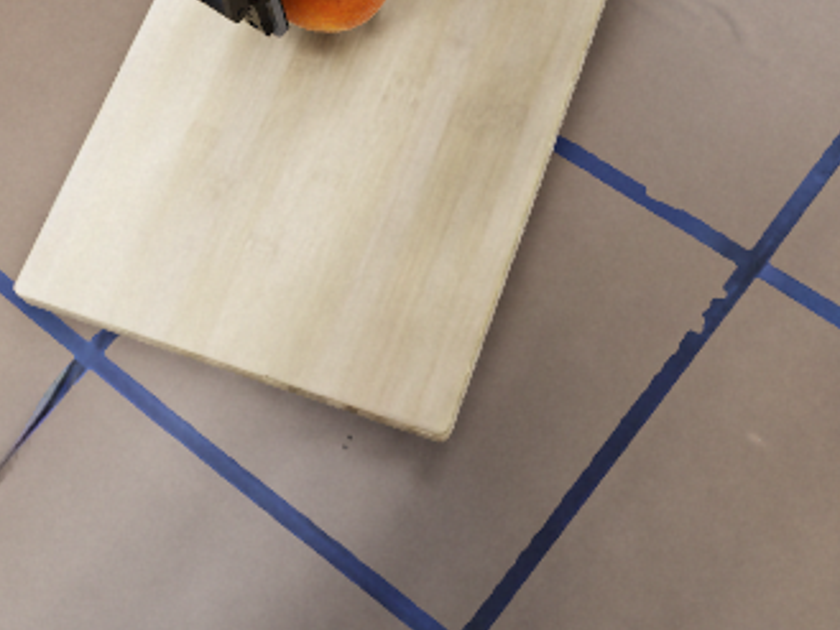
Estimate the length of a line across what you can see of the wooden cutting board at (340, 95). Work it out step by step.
Actual size ≈ 24.0 cm
Edge pixels: (142, 25), (546, 169)
Size in the image = sqrt((546 - 142)^2 + (169 - 25)^2) = 429 px
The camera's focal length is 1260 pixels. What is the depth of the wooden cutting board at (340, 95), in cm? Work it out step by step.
Depth = focal length * actual size / size in the image = 1260 * 24.0 / 429 = 70.5 cm
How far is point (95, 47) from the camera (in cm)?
72.7
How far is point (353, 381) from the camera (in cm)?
61.0
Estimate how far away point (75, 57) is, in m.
0.73
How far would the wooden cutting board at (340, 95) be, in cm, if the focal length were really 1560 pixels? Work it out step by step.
Depth = focal length * actual size / size in the image = 1560 * 24.0 / 429 = 87.3 cm
